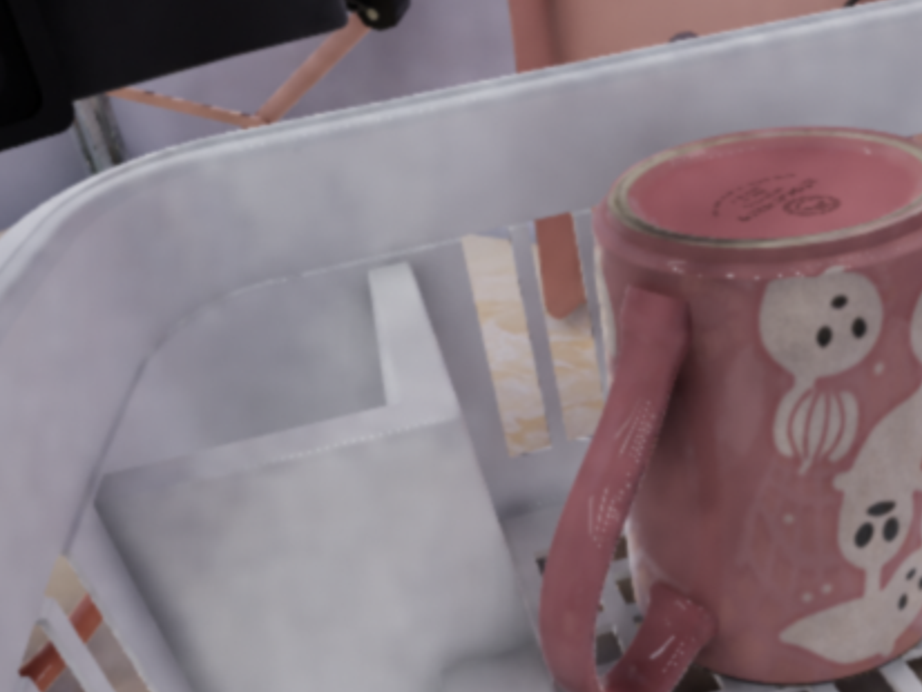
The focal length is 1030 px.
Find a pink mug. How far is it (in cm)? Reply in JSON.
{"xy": [833, 503], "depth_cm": 23.3}
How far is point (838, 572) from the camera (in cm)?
24.4
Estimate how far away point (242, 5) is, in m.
0.161
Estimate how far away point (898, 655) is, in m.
0.265
